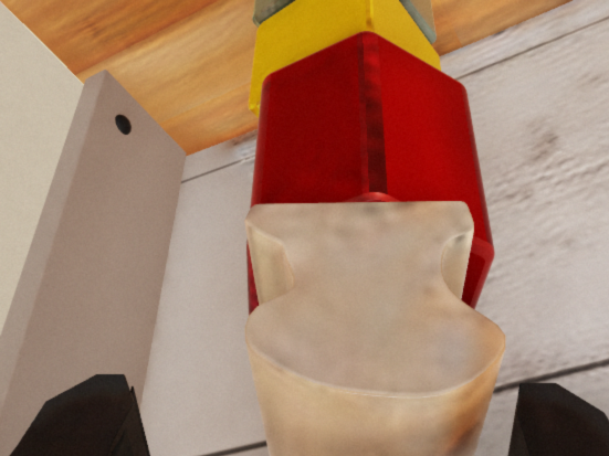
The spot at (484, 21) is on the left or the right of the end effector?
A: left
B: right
B
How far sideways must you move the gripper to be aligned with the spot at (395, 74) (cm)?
Right by 1.1 centimetres
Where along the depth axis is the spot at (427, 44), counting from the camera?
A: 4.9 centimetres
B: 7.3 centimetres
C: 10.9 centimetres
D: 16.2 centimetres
D
